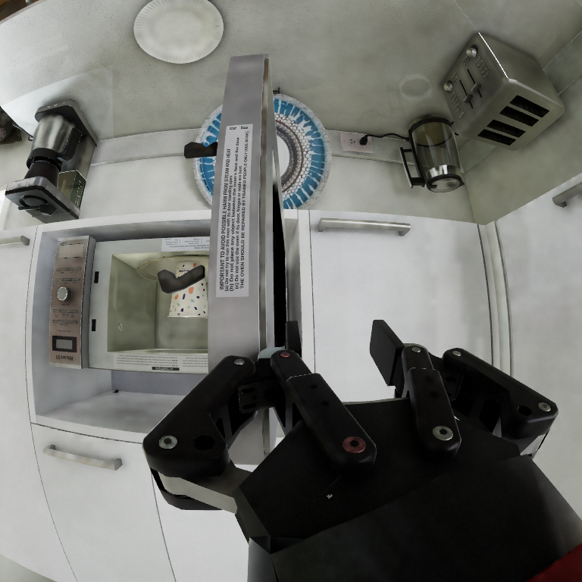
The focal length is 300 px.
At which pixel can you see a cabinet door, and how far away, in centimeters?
[98,472], 41.0 centimeters

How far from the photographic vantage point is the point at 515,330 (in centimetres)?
49.2

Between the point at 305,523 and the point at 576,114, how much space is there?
1029 millimetres

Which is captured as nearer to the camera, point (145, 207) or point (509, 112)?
point (509, 112)

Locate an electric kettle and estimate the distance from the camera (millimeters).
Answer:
(432,161), 837 millimeters

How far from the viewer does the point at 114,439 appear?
0.429 meters

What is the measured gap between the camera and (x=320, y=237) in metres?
0.524

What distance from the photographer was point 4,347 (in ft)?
1.380

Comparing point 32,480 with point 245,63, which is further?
point 32,480

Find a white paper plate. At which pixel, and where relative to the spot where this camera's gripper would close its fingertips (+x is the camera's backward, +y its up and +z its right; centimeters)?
(201, 23), offset (-32.5, 67.5, -24.3)

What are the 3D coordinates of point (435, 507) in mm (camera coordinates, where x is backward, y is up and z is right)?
(-31, -30, 20)

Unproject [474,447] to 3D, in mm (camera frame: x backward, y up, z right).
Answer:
(-66, -45, 53)

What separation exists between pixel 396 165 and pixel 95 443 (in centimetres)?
121.8

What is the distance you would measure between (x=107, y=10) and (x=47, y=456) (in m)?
1.006

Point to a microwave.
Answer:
(111, 298)

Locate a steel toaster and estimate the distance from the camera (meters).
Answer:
[509, 98], 0.479 meters

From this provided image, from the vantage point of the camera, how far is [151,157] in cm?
90.4

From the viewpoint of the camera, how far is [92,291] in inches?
19.92

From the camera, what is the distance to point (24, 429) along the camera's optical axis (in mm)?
399

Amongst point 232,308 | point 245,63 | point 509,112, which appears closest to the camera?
point 232,308

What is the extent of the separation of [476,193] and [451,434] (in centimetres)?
121.3

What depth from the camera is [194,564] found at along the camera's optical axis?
0.395 m

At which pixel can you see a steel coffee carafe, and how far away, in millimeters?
[56,139], 642 millimeters
